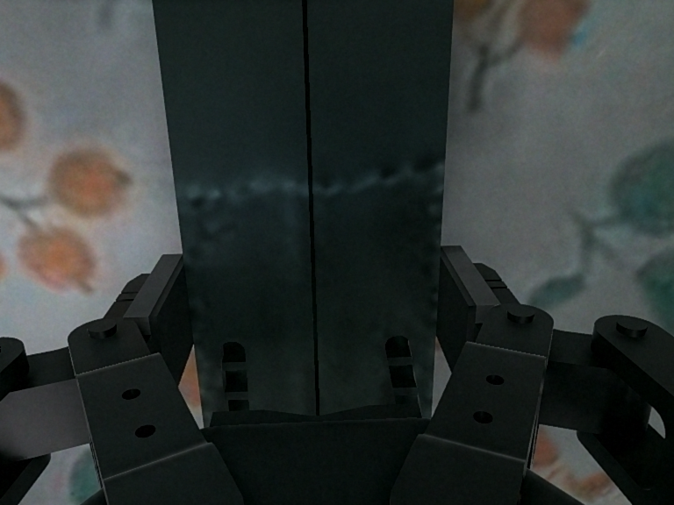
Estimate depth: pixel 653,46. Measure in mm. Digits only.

163

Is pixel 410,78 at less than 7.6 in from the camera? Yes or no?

yes

